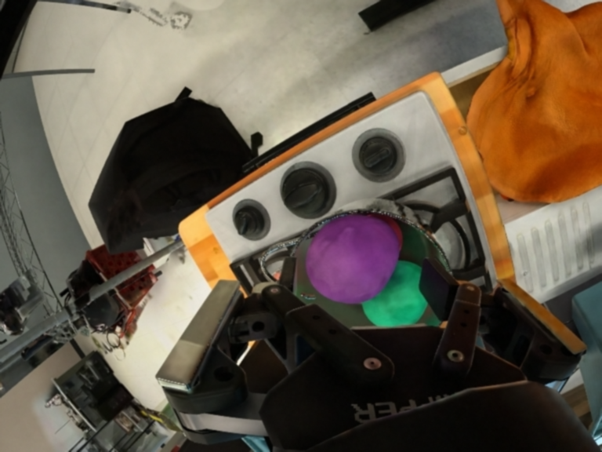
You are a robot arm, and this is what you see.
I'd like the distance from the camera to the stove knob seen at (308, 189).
roughly 10.1 inches
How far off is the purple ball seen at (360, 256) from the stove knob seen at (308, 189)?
roughly 4.4 inches
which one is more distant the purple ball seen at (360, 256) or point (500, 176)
point (500, 176)
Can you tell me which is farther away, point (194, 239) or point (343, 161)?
point (194, 239)
